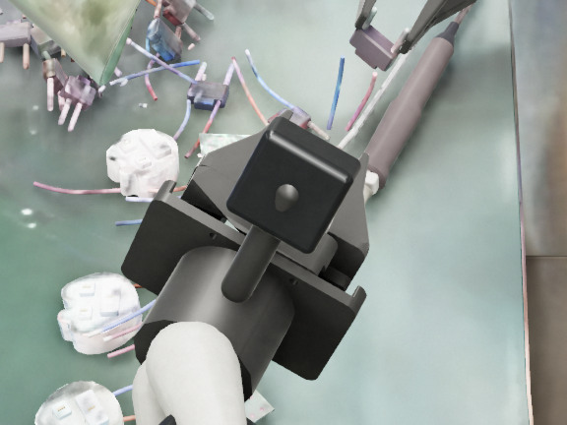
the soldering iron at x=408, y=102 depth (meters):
1.30
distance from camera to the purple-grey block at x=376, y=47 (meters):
1.13
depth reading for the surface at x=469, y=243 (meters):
1.26
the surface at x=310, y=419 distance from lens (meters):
1.19
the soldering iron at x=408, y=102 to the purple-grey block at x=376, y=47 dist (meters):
0.17
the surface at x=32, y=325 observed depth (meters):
1.23
